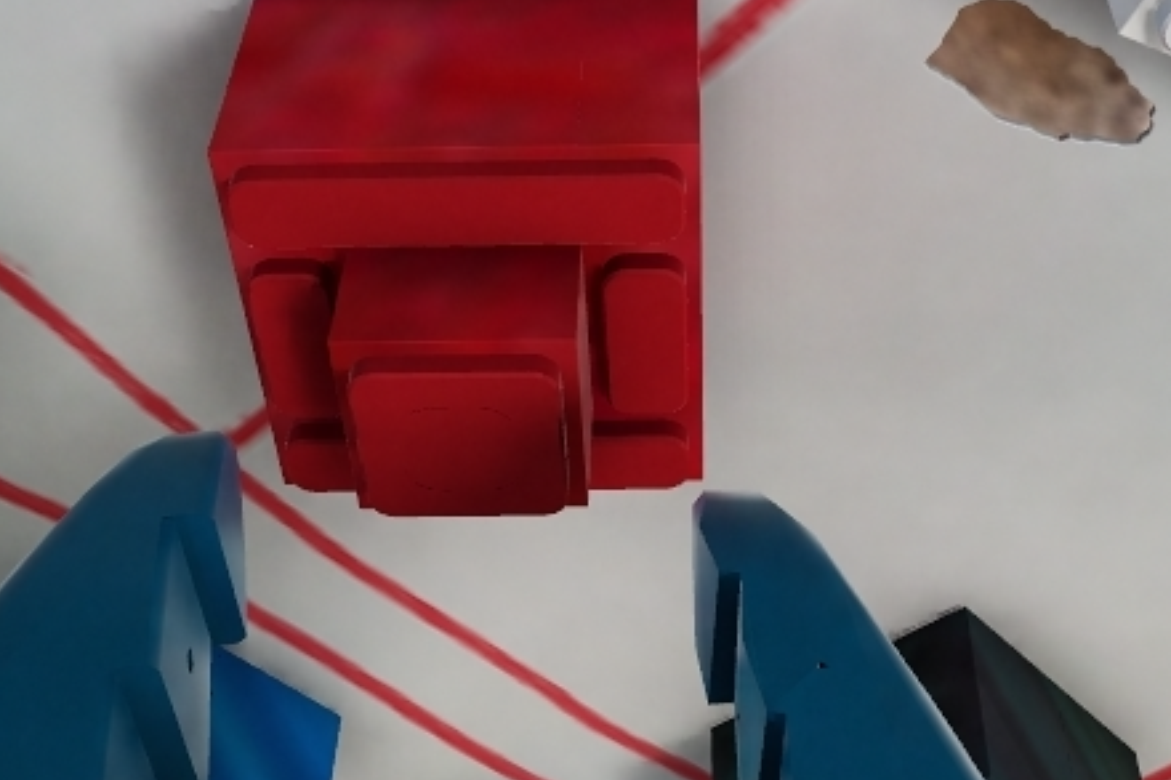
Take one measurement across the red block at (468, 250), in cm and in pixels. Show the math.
Actual size ≈ 3.2 cm
Edges: (231, 255), (702, 246)
Size in pixels = sqrt((702 - 231)^2 + (255 - 246)^2) = 471 px
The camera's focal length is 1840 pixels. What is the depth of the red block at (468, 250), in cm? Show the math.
Depth = focal length * actual size / size in pixels = 1840 * 3.2 / 471 = 12.5 cm
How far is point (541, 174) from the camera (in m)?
0.118
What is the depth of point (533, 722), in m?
0.194
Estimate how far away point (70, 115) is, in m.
0.142
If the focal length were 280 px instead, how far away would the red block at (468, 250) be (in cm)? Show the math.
Depth = focal length * actual size / size in pixels = 280 * 3.2 / 471 = 1.9 cm
